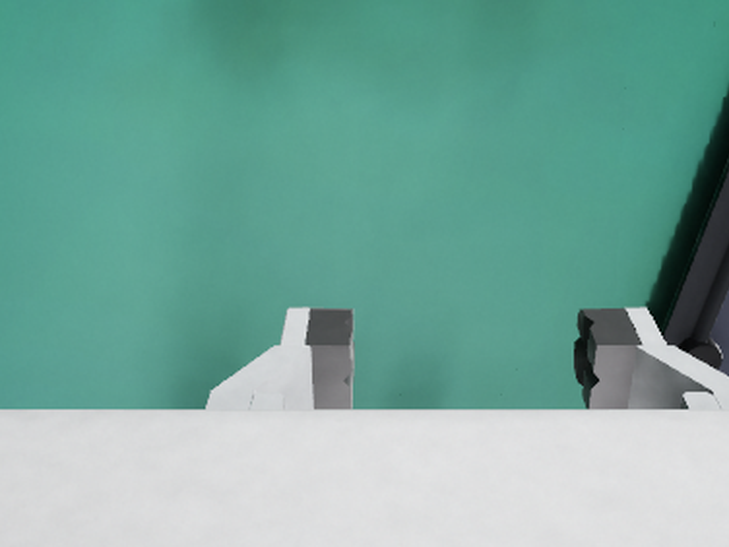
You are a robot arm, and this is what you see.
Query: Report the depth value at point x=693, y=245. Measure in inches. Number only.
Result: 10.7
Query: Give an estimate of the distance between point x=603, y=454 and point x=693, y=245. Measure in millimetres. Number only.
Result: 157
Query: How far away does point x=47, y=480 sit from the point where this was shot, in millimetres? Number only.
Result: 133
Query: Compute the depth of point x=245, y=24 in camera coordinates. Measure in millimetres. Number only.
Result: 236
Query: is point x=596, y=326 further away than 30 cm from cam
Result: no
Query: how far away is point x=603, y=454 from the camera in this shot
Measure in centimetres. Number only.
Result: 13.5
